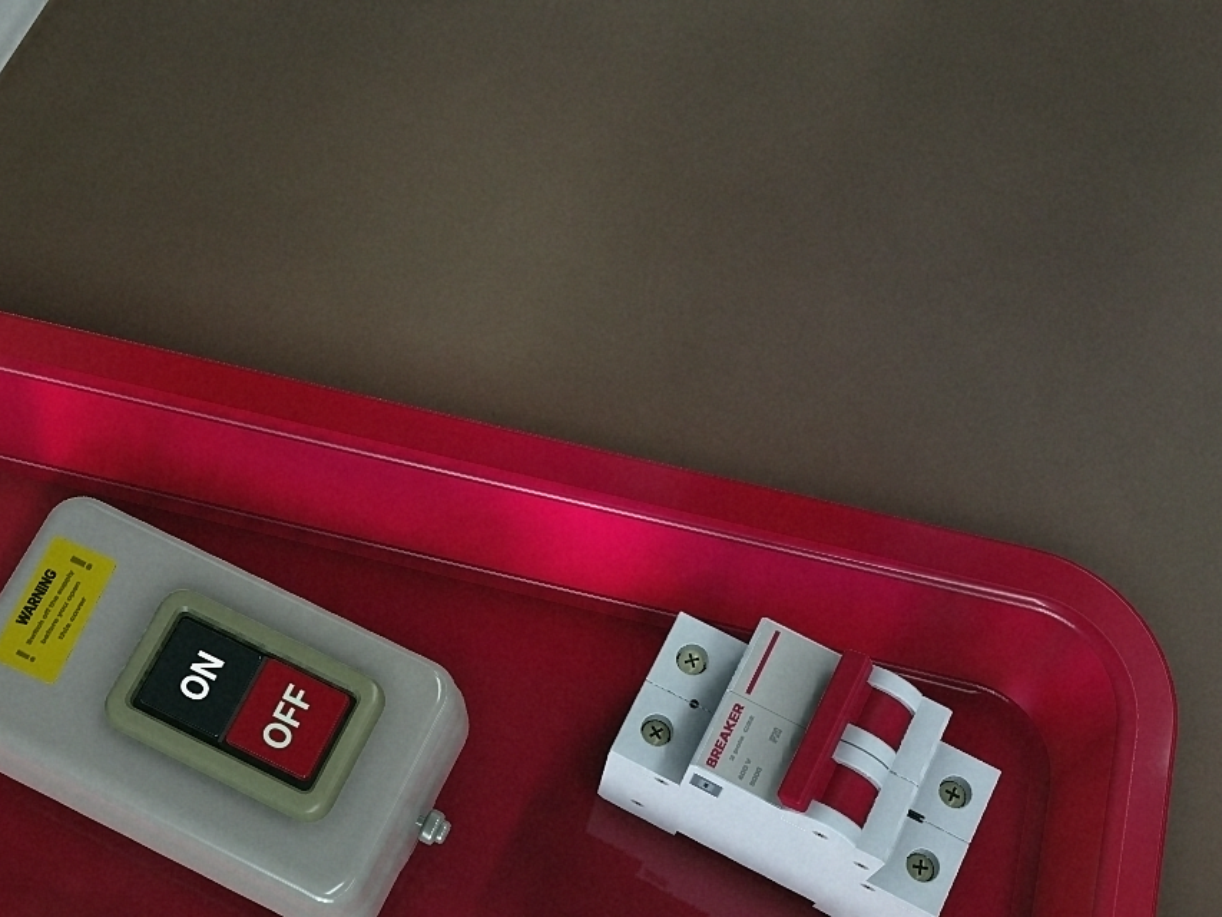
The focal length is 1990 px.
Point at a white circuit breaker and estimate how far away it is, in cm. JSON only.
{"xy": [840, 805], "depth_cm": 39.8}
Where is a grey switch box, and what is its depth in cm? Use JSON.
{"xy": [292, 722], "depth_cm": 41.8}
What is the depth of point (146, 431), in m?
0.48
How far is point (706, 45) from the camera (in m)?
0.55
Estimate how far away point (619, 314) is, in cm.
51.9
